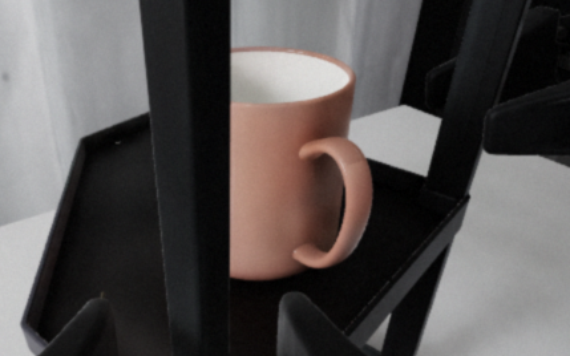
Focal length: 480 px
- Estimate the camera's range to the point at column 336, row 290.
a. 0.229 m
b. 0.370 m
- a
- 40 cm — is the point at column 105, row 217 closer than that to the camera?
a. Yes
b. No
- a
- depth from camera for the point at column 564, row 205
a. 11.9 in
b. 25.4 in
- b
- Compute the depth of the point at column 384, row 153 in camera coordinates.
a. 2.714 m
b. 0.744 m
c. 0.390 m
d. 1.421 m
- b
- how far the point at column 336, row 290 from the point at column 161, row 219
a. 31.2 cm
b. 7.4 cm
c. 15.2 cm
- c
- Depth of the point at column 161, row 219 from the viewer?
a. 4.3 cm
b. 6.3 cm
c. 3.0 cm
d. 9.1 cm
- d
